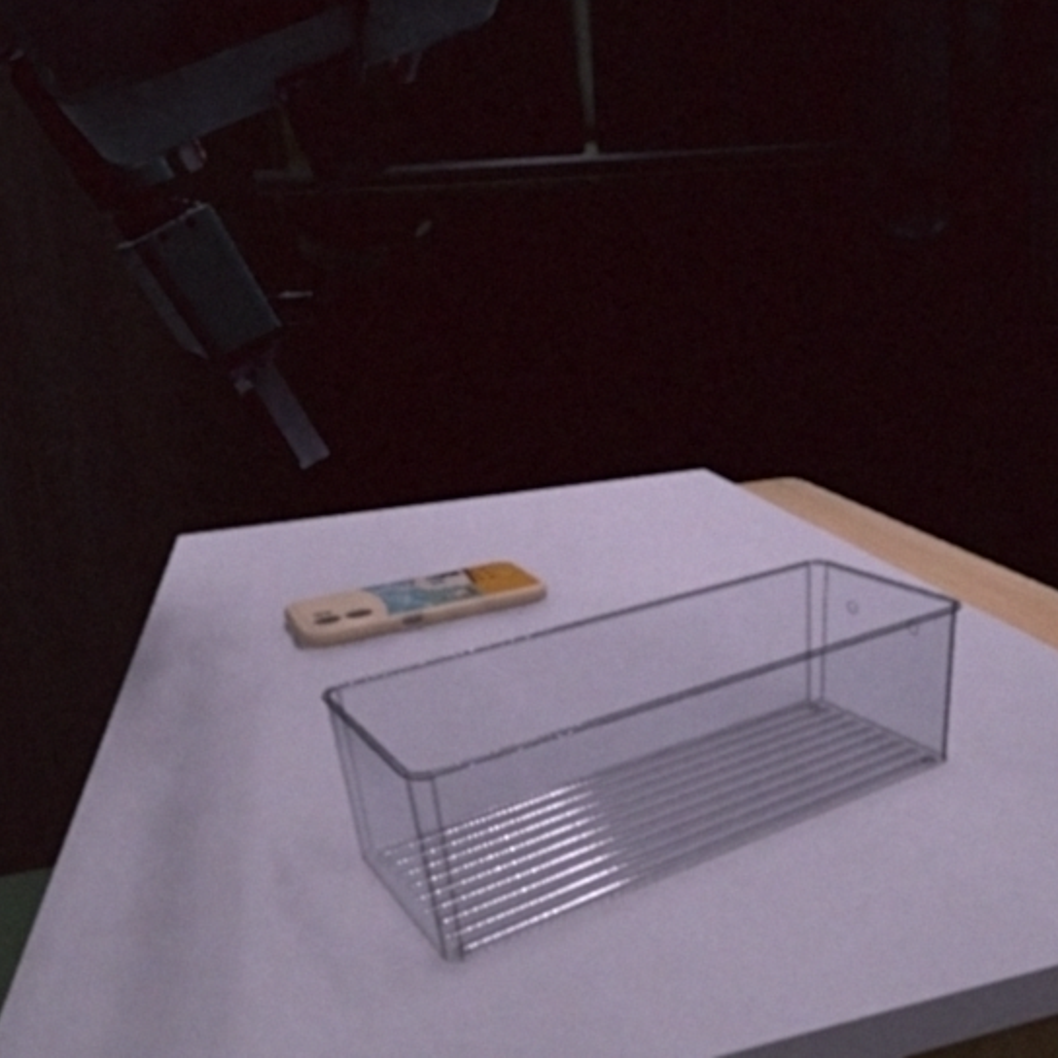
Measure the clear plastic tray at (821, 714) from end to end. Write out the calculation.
True size ≈ 25.3 cm
Edge pixels: (356, 834), (950, 677)
Apparent size = √((950 − 356)² + (834 − 677)²) = 614 px
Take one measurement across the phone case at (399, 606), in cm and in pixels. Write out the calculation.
True size ≈ 16.6 cm
Edge pixels: (291, 628), (540, 578)
Apparent size = √((540 − 291)² + (628 − 578)²) = 254 px
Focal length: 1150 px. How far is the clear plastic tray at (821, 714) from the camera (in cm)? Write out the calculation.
Distance from the camera = focal length × true size / apparent size = 1150 × 25.3 / 614 = 47.4 cm
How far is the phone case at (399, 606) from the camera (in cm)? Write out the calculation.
Distance from the camera = focal length × true size / apparent size = 1150 × 16.6 / 254 = 75.2 cm
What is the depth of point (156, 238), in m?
0.604
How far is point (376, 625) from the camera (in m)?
0.724
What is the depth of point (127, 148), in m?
0.381
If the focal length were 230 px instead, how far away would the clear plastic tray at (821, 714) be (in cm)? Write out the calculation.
Distance from the camera = focal length × true size / apparent size = 230 × 25.3 / 614 = 9.5 cm
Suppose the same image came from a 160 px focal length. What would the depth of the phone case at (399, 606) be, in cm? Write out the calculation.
Distance from the camera = focal length × true size / apparent size = 160 × 16.6 / 254 = 10.5 cm
